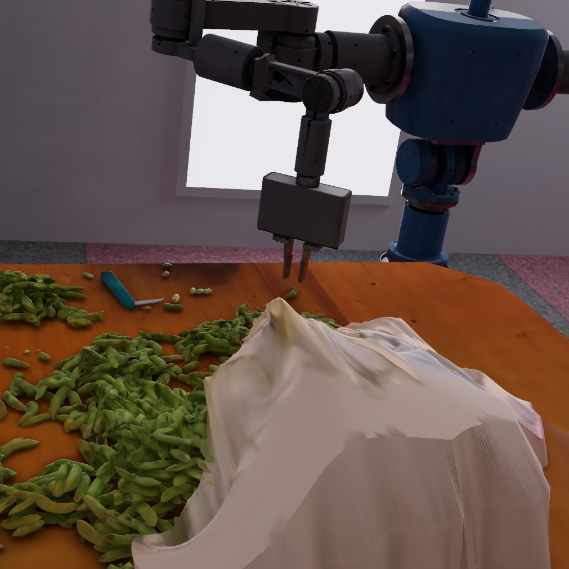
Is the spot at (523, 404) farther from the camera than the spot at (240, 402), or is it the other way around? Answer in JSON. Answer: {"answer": "spot at (523, 404)"}
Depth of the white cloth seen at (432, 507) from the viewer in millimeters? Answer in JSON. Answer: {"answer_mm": 806}
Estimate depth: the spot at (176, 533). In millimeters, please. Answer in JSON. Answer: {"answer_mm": 808}
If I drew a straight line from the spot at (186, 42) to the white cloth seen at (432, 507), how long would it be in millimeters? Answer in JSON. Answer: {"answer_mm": 919}
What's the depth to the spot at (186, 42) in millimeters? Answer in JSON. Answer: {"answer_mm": 1429}
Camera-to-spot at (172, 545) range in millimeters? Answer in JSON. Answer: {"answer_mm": 792}
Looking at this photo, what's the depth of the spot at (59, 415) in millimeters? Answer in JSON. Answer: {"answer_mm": 1033}
